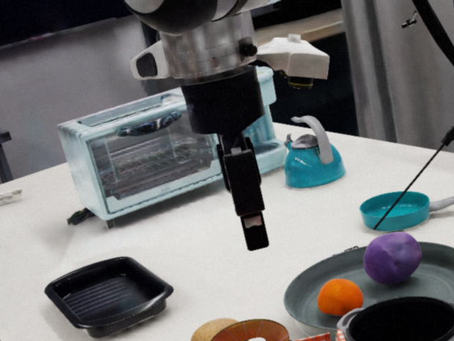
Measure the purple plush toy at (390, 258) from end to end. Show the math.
True span ≈ 7.7 cm
Opposite edges: (371, 278), (412, 236)
Span in the image = √((412 − 371)² + (278 − 236)²) = 59 px
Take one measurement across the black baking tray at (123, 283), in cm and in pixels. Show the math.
True span ≈ 14.9 cm
Opposite edges: (63, 314), (156, 275)
Span in the image = √((156 − 63)² + (314 − 275)²) = 101 px
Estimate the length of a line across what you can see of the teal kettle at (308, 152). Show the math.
True span ≈ 10.0 cm
Opposite edges: (288, 152), (339, 152)
Span in the image = 339 − 288 = 51 px
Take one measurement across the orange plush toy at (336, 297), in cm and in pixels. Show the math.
True span ≈ 5.7 cm
Opposite edges: (317, 297), (363, 297)
Span in the image = 363 − 317 = 46 px
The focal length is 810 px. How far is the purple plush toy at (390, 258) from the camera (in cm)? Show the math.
Distance = focal length × true span ÷ span in the image = 810 × 7.7 ÷ 59 = 105.7 cm
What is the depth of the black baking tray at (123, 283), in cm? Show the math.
Distance = focal length × true span ÷ span in the image = 810 × 14.9 ÷ 101 = 119.5 cm
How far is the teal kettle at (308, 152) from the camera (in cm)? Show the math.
Distance = focal length × true span ÷ span in the image = 810 × 10.0 ÷ 51 = 158.8 cm
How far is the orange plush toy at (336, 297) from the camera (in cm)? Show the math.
Distance = focal length × true span ÷ span in the image = 810 × 5.7 ÷ 46 = 100.4 cm
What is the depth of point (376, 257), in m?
1.050
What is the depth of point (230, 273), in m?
1.258
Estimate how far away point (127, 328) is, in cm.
114.6
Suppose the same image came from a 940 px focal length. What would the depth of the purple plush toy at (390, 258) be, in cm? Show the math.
Distance = focal length × true span ÷ span in the image = 940 × 7.7 ÷ 59 = 122.7 cm
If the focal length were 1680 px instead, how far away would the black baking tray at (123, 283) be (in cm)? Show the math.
Distance = focal length × true span ÷ span in the image = 1680 × 14.9 ÷ 101 = 247.8 cm
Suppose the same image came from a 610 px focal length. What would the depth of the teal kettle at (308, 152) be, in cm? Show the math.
Distance = focal length × true span ÷ span in the image = 610 × 10.0 ÷ 51 = 119.6 cm
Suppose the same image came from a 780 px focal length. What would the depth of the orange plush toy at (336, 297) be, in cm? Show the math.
Distance = focal length × true span ÷ span in the image = 780 × 5.7 ÷ 46 = 96.7 cm
